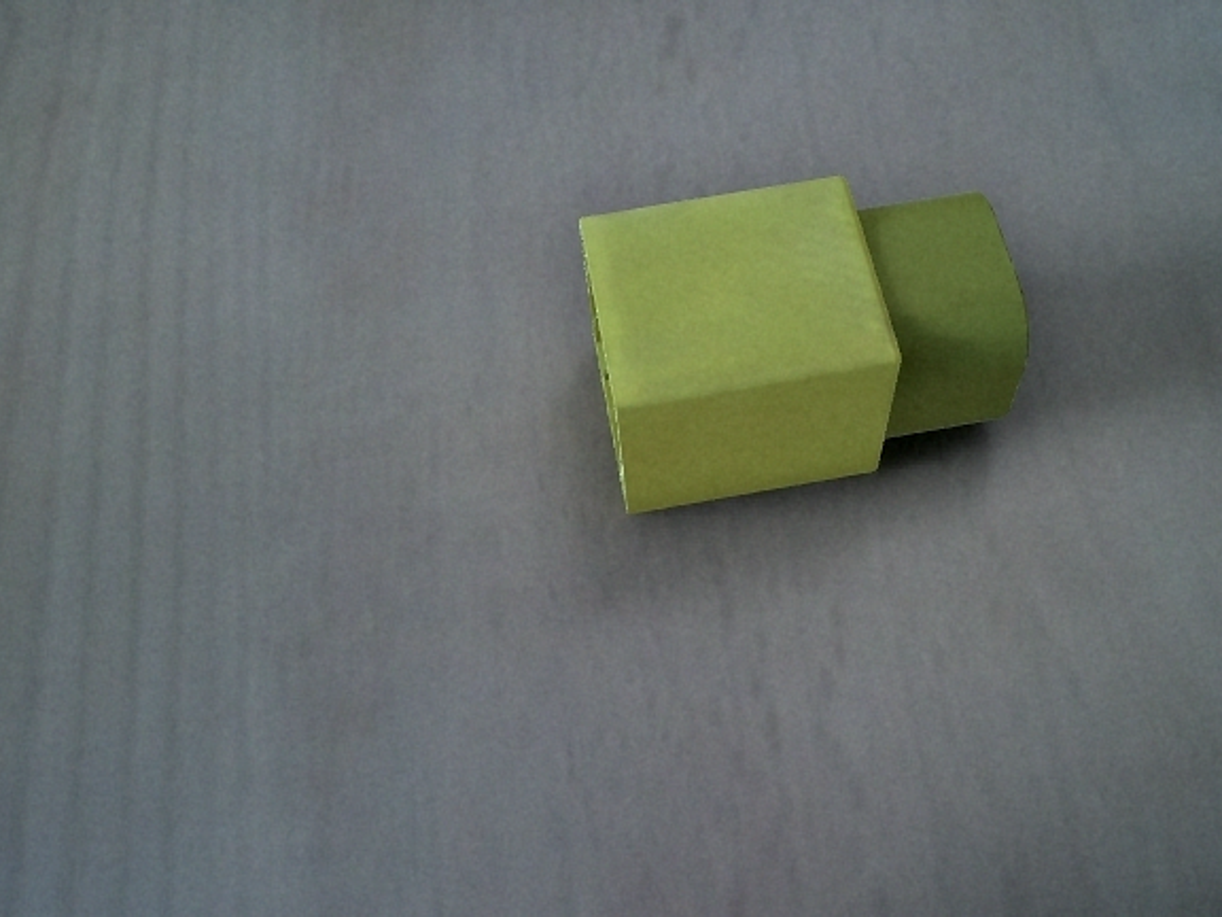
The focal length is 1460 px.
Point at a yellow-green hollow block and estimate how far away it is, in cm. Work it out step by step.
Position in the image: (743, 391)
Edges: (598, 366), (1024, 295)
Apparent size = √((1024 − 598)² + (366 − 295)²) = 432 px
True size ≈ 5.6 cm
Distance = focal length × true size ÷ apparent size = 1460 × 5.6 ÷ 432 = 18.9 cm
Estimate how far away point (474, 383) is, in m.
0.220
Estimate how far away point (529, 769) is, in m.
0.192
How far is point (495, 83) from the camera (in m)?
0.248
